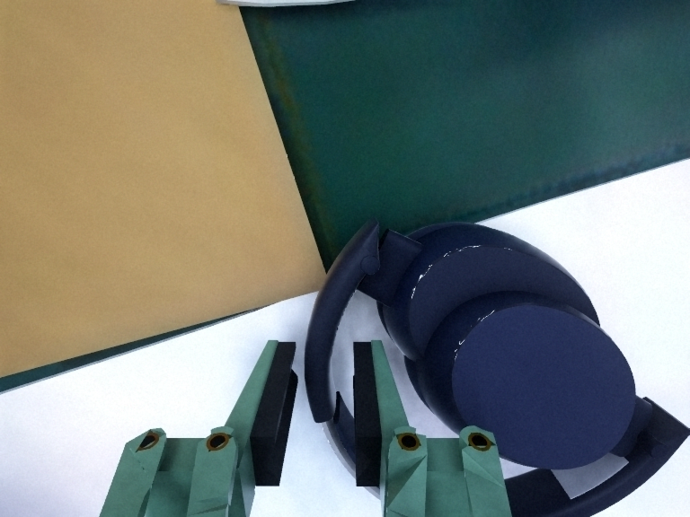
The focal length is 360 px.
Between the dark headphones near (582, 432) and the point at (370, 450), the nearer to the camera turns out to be the point at (370, 450).
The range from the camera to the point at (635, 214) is 0.186 m.
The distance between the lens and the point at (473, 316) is 0.136 m.
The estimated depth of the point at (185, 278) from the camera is 0.167 m.
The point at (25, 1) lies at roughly 0.143 m from the camera.
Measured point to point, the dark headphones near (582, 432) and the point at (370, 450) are 0.100 m apart.
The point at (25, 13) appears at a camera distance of 0.144 m.
